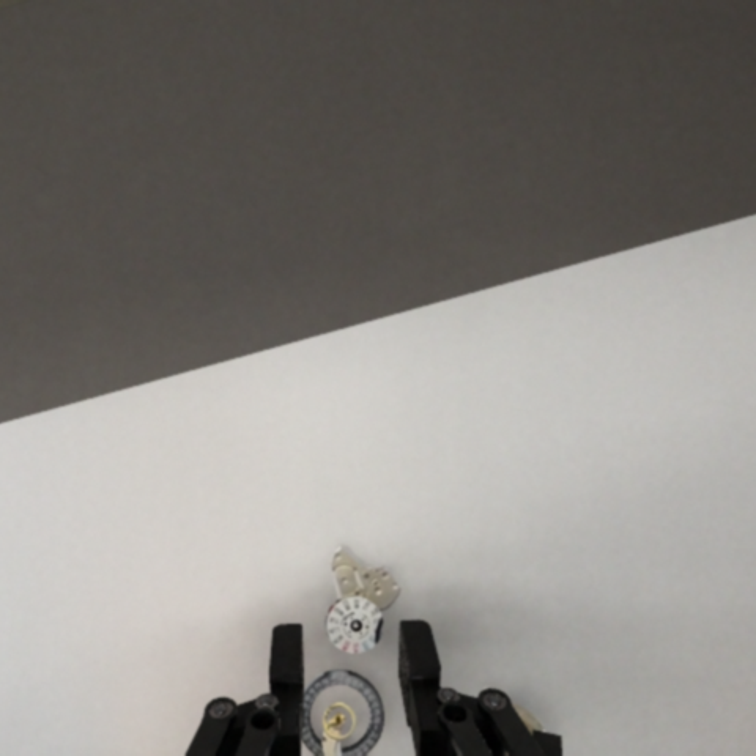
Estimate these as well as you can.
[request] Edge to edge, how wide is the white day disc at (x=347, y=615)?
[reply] 17 mm.
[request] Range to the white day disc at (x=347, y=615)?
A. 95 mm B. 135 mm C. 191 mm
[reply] C
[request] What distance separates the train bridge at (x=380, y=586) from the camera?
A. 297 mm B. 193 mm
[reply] B
